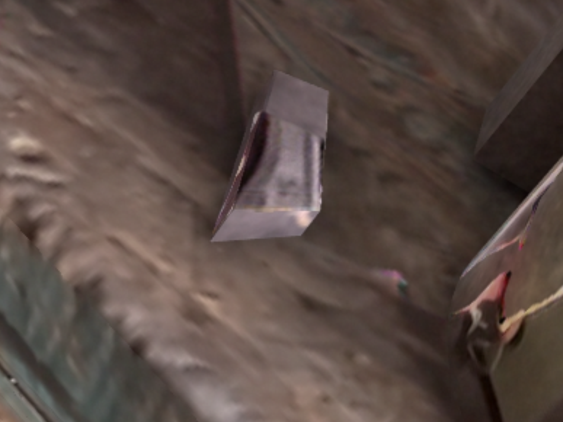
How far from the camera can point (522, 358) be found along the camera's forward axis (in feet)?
1.01

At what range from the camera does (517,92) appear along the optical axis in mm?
370

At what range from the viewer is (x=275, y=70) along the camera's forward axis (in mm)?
358

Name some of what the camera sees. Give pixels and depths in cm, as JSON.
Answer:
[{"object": "small grey metal wedge", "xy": [249, 208], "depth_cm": 32.4}]

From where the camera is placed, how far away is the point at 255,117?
35.1cm

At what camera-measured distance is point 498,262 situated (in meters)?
0.33

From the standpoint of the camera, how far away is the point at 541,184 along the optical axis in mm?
330

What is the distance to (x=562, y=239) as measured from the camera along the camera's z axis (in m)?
0.30
